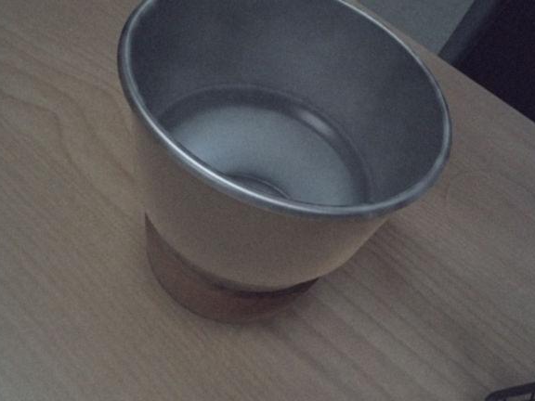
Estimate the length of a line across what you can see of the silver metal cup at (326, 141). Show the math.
Physical size ≈ 7.5 cm
Edge pixels: (133, 171), (451, 122)
Size in pixels = √((451 - 133)² + (171 - 122)²) = 322 px
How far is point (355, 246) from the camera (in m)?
0.096
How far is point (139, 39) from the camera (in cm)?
8.7
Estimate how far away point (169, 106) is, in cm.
12.4
